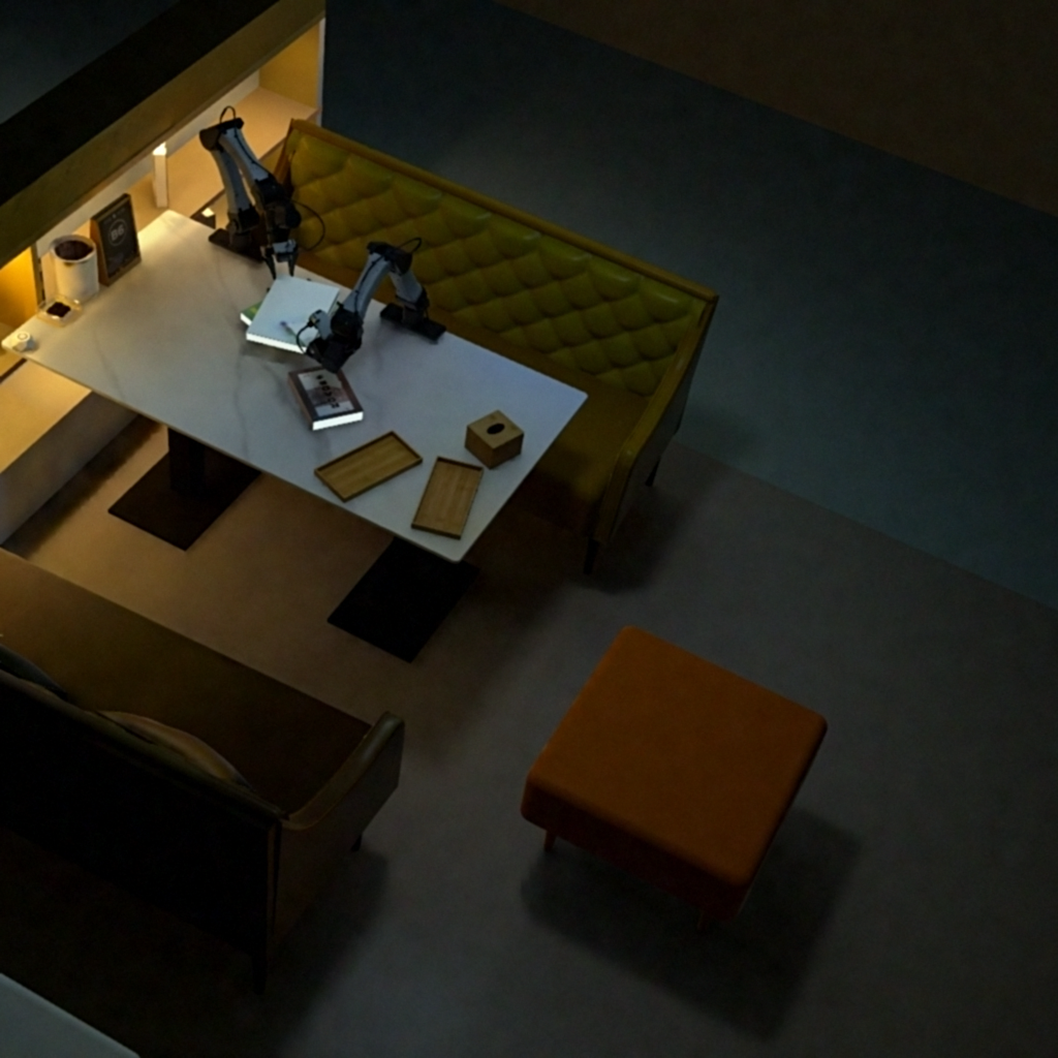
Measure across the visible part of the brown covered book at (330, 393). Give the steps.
True span ≈ 15.6 cm
Edge pixels: (301, 408), (349, 384)
Span in the image = sqrt((349 - 301)^2 + (408 - 384)^2) = 54 px
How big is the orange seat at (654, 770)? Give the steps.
True span ≈ 63.4 cm
Edge pixels: (561, 723), (778, 832)
Span in the image = sqrt((778 - 561)^2 + (832 - 723)^2) = 243 px
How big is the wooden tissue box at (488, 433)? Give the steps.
True span ≈ 15.2 cm
Edge pixels: (474, 421), (514, 457)
Span in the image = sqrt((514 - 474)^2 + (457 - 421)^2) = 54 px
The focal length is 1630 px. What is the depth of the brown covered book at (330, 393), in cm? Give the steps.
Depth = focal length * true span / span in the image = 1630 * 15.6 / 54 = 470.9 cm
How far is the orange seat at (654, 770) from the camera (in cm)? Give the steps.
Depth = focal length * true span / span in the image = 1630 * 63.4 / 243 = 425.3 cm
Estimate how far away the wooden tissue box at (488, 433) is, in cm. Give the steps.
Depth = focal length * true span / span in the image = 1630 * 15.2 / 54 = 458.8 cm
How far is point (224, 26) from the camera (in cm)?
514.8
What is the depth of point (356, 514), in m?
4.362
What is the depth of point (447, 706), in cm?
489.2
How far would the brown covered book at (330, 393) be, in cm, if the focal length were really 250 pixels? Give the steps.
Depth = focal length * true span / span in the image = 250 * 15.6 / 54 = 72.2 cm
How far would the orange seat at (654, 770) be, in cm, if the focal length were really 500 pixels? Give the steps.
Depth = focal length * true span / span in the image = 500 * 63.4 / 243 = 130.5 cm
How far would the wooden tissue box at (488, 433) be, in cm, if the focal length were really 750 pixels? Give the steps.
Depth = focal length * true span / span in the image = 750 * 15.2 / 54 = 211.1 cm
